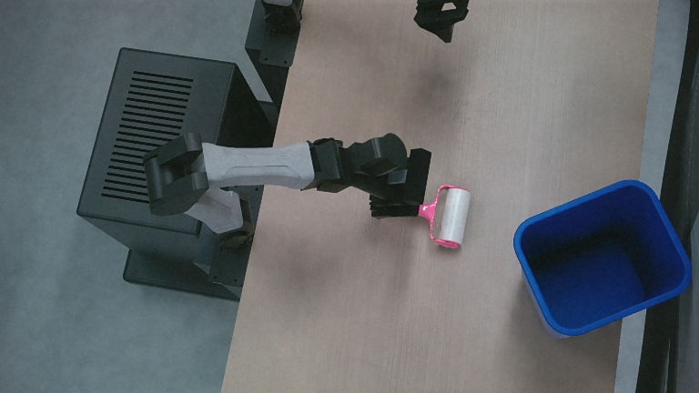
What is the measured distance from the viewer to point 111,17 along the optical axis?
286.0 cm

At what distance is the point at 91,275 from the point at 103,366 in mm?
249

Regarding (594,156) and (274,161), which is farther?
(594,156)

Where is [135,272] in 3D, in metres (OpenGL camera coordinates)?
(-0.551, -0.196, -2.531)

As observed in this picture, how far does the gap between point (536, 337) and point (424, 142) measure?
1.376ft

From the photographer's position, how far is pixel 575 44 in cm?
189.2

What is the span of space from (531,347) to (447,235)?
0.25 metres

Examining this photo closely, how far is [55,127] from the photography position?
2786 millimetres

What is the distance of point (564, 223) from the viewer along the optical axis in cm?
163.4

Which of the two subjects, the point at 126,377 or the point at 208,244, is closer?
the point at 208,244

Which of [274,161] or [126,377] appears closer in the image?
[274,161]

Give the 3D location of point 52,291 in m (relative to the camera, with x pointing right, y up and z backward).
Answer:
(-0.803, -0.257, -2.658)

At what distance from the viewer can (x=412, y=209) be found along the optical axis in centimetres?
166.5

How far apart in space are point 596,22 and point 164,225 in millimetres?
980

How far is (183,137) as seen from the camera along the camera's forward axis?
1.47 metres

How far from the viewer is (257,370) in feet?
5.88

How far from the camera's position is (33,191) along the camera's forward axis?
2.74m
